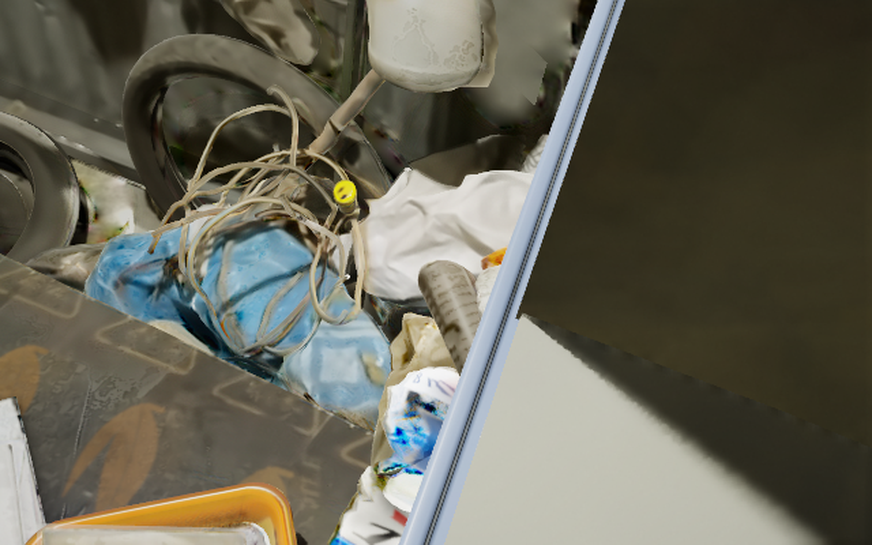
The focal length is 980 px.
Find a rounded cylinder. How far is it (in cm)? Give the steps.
Location: (459, 311)
Opposite edges: (436, 323), (476, 304)
Span in the image = √((476 - 436)² + (323 - 304)²) = 44 px
True span ≈ 2.0 cm
Distance = focal length · true span / span in the image = 980 · 2.0 / 44 = 44.5 cm
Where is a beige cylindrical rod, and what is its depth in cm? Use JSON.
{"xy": [348, 108], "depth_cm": 141.2}
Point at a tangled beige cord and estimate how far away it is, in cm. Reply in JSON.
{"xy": [344, 191], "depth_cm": 132.9}
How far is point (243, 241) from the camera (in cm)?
146.2
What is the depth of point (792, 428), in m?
0.216
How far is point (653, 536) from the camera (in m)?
0.195
